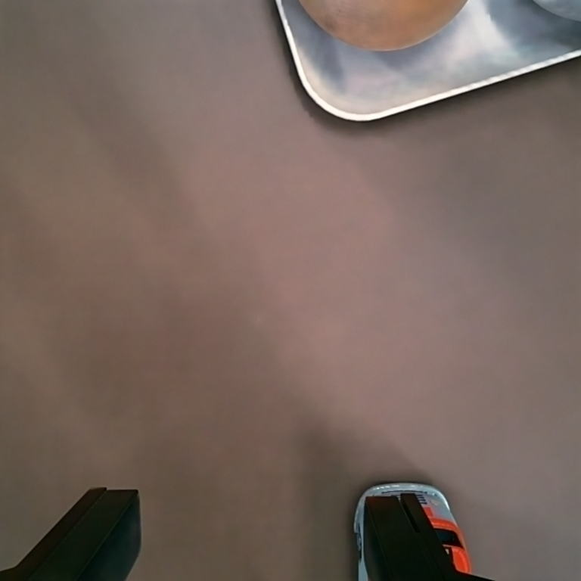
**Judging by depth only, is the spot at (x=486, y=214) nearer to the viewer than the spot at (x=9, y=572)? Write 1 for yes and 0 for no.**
0

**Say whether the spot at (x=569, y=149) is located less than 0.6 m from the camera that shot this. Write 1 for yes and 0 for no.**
1

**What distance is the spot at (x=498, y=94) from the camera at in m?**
About 0.271 m.

